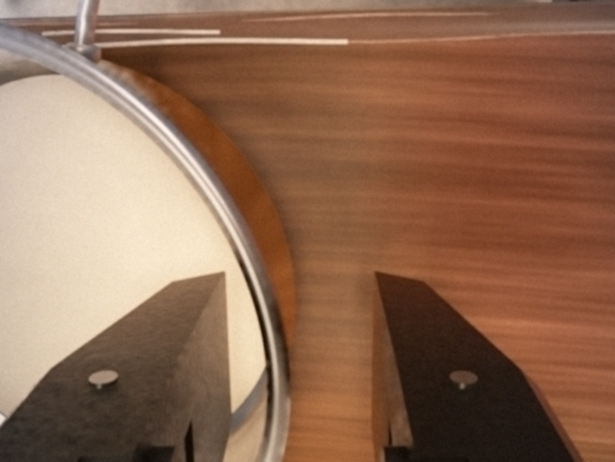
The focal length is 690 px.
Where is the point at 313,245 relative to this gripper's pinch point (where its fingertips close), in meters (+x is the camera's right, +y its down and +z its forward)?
(0.002, -0.015, 0.020)

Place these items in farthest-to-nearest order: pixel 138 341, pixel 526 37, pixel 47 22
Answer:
pixel 47 22
pixel 526 37
pixel 138 341

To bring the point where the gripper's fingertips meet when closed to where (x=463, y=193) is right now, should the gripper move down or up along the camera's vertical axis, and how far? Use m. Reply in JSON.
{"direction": "up", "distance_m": 0.024}

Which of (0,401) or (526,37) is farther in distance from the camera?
(0,401)

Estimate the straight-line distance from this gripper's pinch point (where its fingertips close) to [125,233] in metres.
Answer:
0.045

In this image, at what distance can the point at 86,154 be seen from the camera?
0.420 feet

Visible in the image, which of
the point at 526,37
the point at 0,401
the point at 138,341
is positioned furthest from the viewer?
the point at 0,401

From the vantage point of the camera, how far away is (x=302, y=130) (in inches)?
4.73

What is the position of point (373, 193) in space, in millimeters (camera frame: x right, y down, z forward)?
(12, -7, 121)

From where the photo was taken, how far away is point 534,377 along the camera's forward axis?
0.406 ft

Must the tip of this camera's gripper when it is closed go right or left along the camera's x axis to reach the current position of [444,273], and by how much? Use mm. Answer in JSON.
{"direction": "right", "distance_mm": 25}

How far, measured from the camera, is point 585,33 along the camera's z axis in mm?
106

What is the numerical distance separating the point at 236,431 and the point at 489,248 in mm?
60

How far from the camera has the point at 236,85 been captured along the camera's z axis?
4.74 inches

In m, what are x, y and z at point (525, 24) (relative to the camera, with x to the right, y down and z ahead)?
(0.034, -0.033, 0.108)

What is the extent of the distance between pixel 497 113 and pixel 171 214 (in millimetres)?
61

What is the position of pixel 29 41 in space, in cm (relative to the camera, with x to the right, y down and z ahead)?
(-3.5, -2.4, 8.8)

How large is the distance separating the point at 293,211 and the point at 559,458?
0.079 metres

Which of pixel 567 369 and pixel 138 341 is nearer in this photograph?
pixel 138 341

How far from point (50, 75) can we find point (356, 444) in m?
0.090

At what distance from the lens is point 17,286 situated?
14.0 cm

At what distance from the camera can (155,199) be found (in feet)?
0.418

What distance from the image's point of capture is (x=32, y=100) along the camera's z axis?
127 mm

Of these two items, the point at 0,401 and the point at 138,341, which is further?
the point at 0,401

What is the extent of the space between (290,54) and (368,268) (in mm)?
40

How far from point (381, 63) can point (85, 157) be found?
2.24 inches

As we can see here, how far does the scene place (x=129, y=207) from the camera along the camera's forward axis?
12.9cm
